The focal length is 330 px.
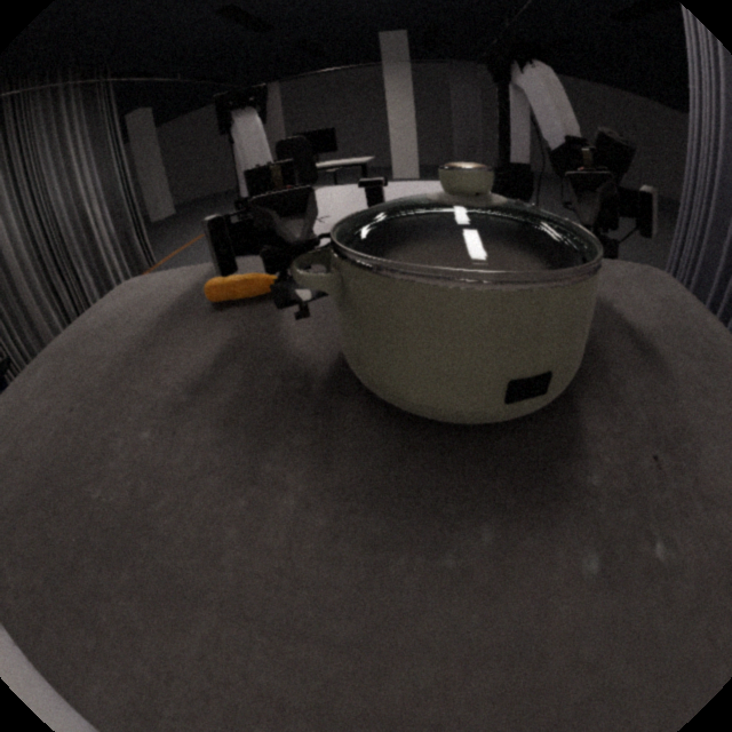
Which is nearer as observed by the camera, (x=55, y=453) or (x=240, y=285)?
(x=55, y=453)

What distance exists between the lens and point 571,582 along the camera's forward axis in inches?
5.93

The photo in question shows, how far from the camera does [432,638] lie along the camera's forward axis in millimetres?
142

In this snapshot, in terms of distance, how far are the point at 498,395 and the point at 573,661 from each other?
0.618 ft

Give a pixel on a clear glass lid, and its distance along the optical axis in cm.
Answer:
(426, 233), 19.8 cm

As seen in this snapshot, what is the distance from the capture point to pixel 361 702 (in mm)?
114

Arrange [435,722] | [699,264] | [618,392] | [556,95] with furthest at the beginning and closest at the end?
[699,264], [556,95], [618,392], [435,722]

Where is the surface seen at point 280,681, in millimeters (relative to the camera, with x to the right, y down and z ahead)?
(-49, 182, 125)

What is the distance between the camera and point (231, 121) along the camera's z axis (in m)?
0.39

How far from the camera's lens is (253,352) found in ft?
1.26

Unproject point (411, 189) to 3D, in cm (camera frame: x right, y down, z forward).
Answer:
(15.8, -61.9, 104.0)

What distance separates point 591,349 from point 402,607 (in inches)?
13.21

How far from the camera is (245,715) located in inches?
4.10

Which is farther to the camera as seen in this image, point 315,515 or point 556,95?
point 556,95

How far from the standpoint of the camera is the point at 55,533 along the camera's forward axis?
7.43 inches

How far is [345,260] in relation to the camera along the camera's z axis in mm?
223

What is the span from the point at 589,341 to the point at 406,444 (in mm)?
266

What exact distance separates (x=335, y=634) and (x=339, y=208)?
0.99m

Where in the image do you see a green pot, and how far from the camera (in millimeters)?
(420, 329), 204 millimeters
